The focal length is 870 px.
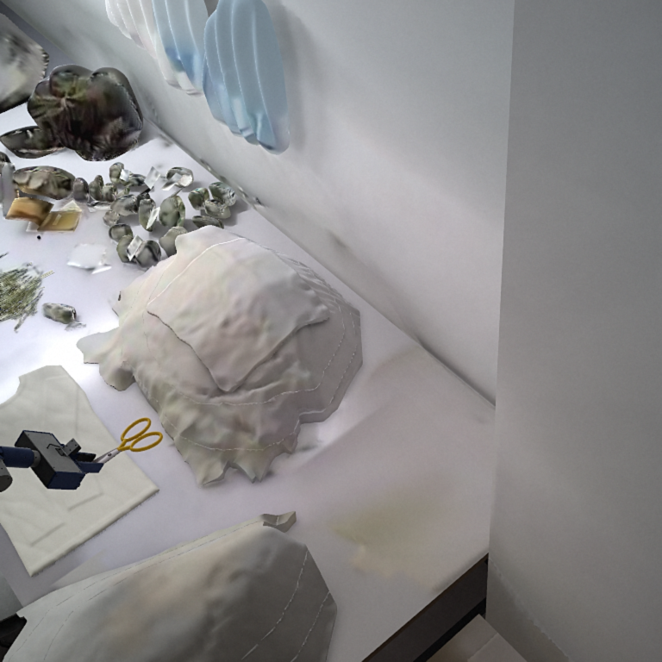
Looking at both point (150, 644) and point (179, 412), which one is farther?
point (179, 412)

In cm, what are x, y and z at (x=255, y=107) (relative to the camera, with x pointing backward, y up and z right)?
(-240.4, 61.5, -20.7)

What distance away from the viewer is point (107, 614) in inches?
75.34

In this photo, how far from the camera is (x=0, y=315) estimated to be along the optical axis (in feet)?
8.98

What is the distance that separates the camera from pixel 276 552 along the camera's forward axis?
1985 mm

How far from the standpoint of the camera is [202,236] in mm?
2648

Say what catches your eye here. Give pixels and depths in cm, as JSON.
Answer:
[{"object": "yellow handled scissors", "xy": [115, 451], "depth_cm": 209.4}]

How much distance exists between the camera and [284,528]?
2.17 meters

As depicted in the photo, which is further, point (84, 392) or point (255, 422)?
point (84, 392)

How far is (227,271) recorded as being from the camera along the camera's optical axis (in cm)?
244.2

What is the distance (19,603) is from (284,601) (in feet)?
3.40

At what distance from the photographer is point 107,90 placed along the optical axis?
3146 mm

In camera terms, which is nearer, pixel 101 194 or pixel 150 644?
pixel 150 644

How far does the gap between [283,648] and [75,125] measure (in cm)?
208.6

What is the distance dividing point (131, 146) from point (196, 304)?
112.0 centimetres

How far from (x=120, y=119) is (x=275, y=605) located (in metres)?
1.99

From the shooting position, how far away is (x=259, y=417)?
7.573 ft

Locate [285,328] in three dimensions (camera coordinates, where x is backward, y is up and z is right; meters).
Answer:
(-2.345, 0.006, -0.121)
